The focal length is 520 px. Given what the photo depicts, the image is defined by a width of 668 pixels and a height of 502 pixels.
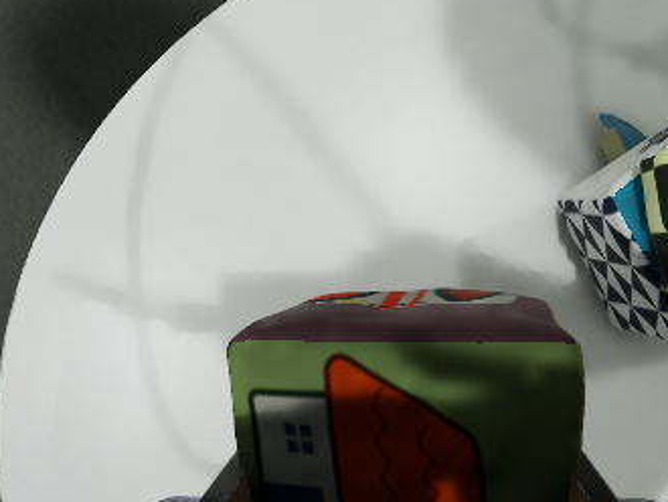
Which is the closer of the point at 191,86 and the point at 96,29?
the point at 191,86

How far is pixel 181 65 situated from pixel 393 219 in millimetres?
153

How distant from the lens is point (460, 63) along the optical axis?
262 millimetres

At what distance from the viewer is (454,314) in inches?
4.45

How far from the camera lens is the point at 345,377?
0.100 metres

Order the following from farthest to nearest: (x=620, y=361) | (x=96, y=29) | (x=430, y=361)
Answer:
1. (x=96, y=29)
2. (x=620, y=361)
3. (x=430, y=361)

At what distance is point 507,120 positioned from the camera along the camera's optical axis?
25.9 centimetres

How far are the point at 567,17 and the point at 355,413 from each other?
0.257 metres

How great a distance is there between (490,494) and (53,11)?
56.51 inches

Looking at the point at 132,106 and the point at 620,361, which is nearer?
the point at 620,361

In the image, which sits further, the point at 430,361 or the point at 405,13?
the point at 405,13

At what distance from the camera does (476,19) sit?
0.259 metres

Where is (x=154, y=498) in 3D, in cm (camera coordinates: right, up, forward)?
(-12.1, -15.4, 29.7)

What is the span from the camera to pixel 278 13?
0.901 feet

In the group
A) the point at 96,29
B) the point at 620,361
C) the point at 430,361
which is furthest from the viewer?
the point at 96,29

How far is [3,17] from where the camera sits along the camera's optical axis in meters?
1.139

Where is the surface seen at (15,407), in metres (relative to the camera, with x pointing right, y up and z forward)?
(-0.230, -0.099, 0.310)

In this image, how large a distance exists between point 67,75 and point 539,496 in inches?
51.83

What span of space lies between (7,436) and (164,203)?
21.3 cm

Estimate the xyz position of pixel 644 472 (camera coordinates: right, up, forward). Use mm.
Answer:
(186, -131, 252)

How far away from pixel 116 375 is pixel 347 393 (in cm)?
24.4

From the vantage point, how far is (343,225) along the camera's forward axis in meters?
0.273

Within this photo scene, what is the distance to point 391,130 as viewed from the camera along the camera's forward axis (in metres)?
0.268
